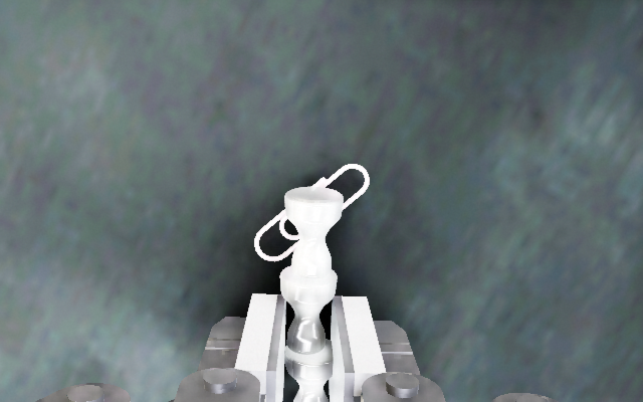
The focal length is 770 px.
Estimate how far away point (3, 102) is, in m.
0.15
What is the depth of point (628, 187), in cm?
15.6
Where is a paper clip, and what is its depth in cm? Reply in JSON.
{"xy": [292, 247], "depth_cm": 15.5}
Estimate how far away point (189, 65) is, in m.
0.15
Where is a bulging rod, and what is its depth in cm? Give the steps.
Position in the image: (304, 338)
Endpoints: (281, 293), (334, 295)
Span in pixels = sqrt((334 - 281)^2 + (295 - 293)^2) = 53 px
Real span: about 1.0 cm
Depth = focal length * real span / span in pixels = 770 * 1.0 / 53 = 14.5 cm
